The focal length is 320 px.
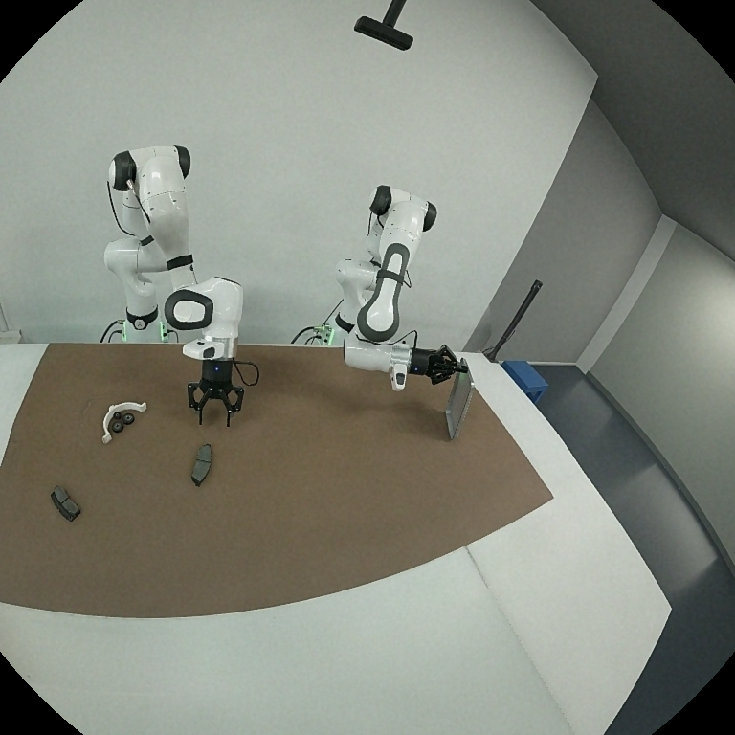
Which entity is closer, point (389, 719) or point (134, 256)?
point (389, 719)

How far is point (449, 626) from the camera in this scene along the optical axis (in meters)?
0.513

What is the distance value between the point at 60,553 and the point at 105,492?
0.593 feet

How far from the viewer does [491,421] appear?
113.7cm

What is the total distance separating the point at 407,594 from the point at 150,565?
52.3 cm

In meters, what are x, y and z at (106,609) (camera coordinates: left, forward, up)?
(0.465, 0.315, -0.431)

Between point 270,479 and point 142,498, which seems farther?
point 270,479

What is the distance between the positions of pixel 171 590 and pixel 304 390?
2.171 ft

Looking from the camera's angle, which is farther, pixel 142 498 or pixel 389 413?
pixel 389 413

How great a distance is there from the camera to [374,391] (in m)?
1.057

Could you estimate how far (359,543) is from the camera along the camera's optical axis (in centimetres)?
62.9

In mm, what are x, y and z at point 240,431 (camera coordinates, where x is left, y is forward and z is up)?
(322, 759, -162)

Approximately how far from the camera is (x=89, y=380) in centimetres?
66.7

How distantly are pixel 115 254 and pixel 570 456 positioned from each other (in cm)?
182.8

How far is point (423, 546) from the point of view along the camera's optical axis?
66.2cm

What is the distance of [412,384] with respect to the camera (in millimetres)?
1161

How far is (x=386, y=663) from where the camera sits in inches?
16.70
